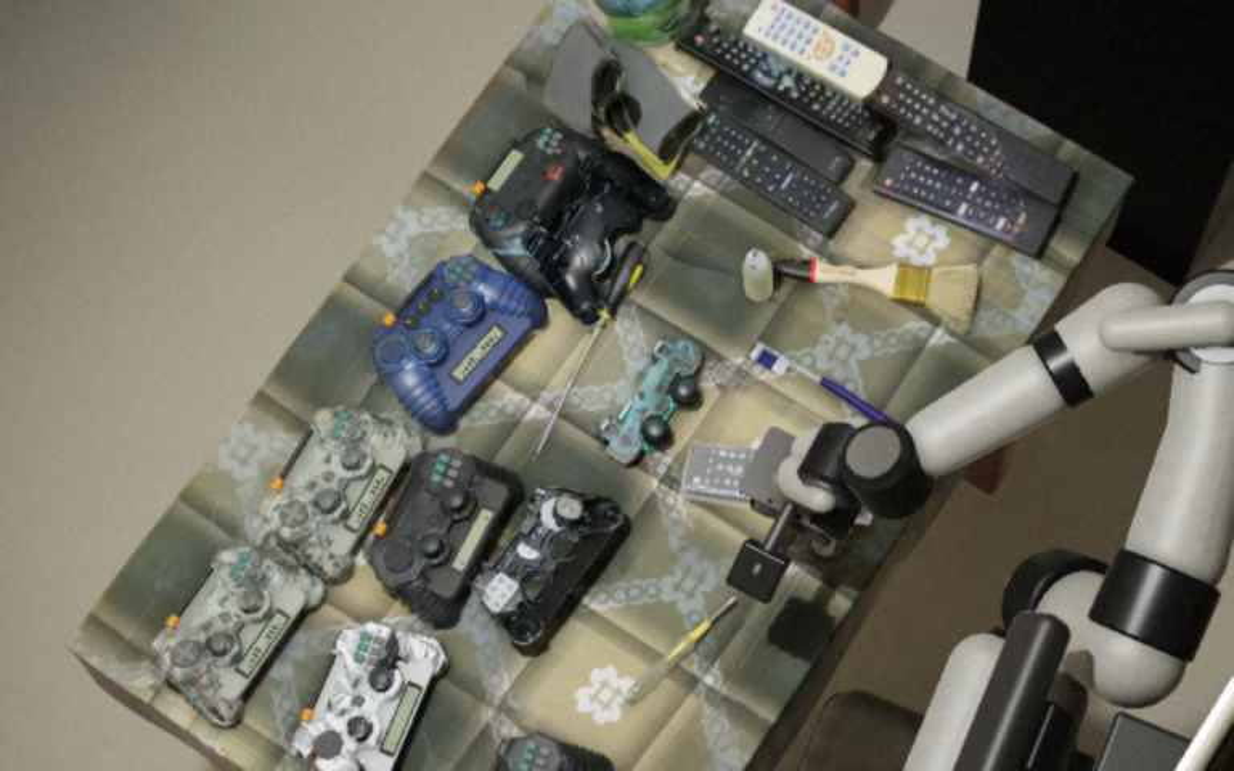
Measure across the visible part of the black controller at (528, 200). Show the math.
Real size: about 14.4 cm
Edges: (503, 268), (557, 127)
Size in pixels = sqrt((557 - 503)^2 + (268 - 127)^2) = 151 px
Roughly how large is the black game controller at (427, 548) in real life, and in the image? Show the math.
Real size: about 14.7 cm
Edges: (401, 599), (477, 456)
Size in pixels = sqrt((477 - 401)^2 + (599 - 456)^2) = 162 px
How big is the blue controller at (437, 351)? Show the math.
Real size: about 15.4 cm
Edges: (397, 397), (507, 273)
Size in pixels = sqrt((507 - 397)^2 + (397 - 273)^2) = 166 px
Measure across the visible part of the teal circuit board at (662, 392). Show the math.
Real size: about 13.0 cm
Edges: (617, 460), (695, 345)
Size in pixels = sqrt((695 - 617)^2 + (460 - 345)^2) = 139 px
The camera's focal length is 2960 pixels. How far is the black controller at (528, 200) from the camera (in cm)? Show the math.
Distance = focal length * real size / size in pixels = 2960 * 14.4 / 151 = 282.3 cm
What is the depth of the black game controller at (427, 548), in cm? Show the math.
Distance = focal length * real size / size in pixels = 2960 * 14.7 / 162 = 268.6 cm
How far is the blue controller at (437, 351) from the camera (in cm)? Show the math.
Distance = focal length * real size / size in pixels = 2960 * 15.4 / 166 = 274.6 cm
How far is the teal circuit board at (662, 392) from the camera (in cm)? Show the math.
Distance = focal length * real size / size in pixels = 2960 * 13.0 / 139 = 276.8 cm
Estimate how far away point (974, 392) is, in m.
2.325
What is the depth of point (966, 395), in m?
2.328
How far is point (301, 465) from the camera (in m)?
2.672
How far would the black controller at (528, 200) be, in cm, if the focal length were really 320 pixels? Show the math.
Distance = focal length * real size / size in pixels = 320 * 14.4 / 151 = 30.5 cm
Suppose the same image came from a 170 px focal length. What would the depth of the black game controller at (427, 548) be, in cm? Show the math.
Distance = focal length * real size / size in pixels = 170 * 14.7 / 162 = 15.4 cm
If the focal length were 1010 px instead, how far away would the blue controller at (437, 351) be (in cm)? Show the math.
Distance = focal length * real size / size in pixels = 1010 * 15.4 / 166 = 93.7 cm
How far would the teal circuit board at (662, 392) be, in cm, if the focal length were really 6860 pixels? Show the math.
Distance = focal length * real size / size in pixels = 6860 * 13.0 / 139 = 641.6 cm
